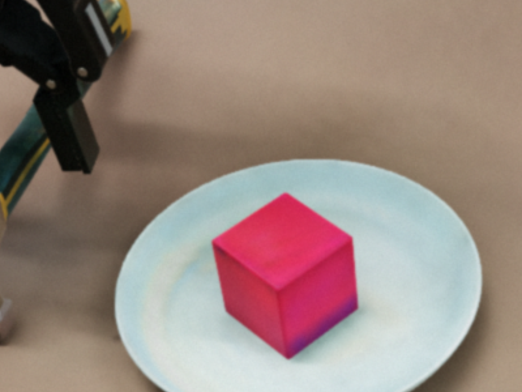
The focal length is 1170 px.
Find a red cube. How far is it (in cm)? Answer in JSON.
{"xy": [257, 258], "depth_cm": 55.4}
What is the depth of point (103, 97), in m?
0.732
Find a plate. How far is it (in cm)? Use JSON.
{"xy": [407, 224], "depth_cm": 63.2}
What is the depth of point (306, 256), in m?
0.553
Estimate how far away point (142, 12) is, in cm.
79.3
